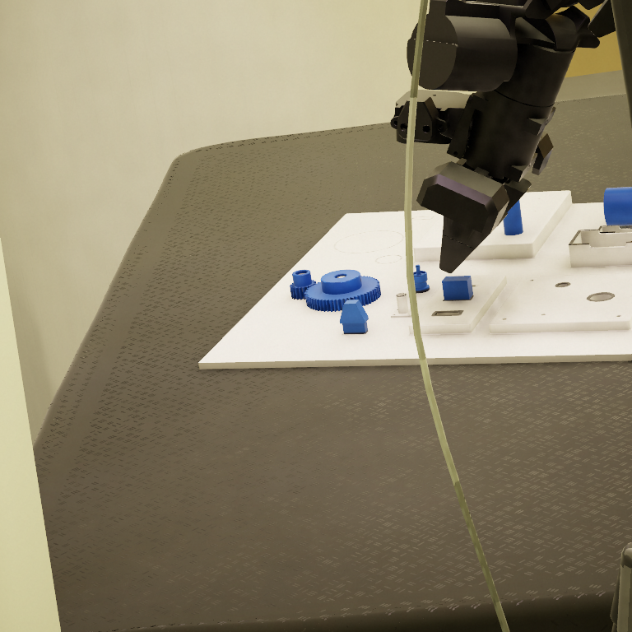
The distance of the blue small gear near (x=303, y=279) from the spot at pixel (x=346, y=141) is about 0.53 m.
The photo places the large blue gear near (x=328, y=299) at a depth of 1.90 m.
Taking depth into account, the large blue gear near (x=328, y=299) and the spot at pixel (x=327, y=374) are 0.14 m apart.
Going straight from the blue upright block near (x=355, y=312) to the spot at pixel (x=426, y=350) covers 0.08 m.
